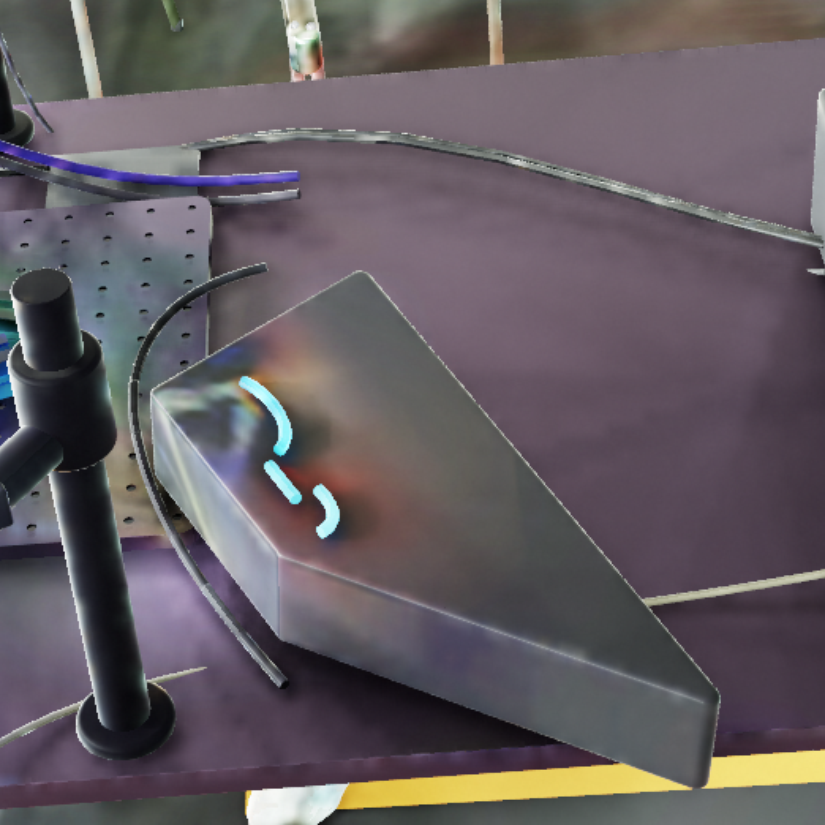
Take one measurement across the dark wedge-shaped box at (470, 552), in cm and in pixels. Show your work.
Physical size ≈ 13.1 cm
Opposite edges: (340, 662), (548, 487)
Apparent size = sqrt((548 - 340)^2 + (662 - 487)^2) = 272 px
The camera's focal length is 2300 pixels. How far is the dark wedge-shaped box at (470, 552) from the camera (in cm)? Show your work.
Depth = focal length * physical size / apparent size = 2300 * 13.1 / 272 = 110.8 cm
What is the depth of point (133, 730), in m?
1.084
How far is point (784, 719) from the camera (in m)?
1.063
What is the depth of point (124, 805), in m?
2.086
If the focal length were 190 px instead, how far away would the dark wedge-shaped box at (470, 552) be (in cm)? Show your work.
Depth = focal length * physical size / apparent size = 190 * 13.1 / 272 = 9.2 cm
